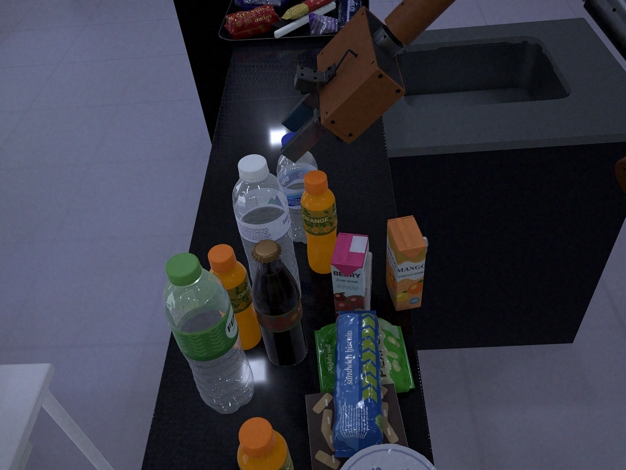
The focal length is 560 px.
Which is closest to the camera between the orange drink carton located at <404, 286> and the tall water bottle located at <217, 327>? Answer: the tall water bottle
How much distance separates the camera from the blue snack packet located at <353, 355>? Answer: approx. 0.61 meters
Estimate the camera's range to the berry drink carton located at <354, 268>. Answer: approx. 0.64 meters
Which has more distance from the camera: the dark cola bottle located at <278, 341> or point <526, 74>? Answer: point <526, 74>
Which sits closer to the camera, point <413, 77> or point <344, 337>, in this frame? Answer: point <344, 337>
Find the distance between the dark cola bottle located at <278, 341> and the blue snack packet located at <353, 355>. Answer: approx. 0.09 meters
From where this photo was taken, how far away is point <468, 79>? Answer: approx. 1.87 meters
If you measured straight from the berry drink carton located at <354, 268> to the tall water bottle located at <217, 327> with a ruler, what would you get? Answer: approx. 0.18 meters
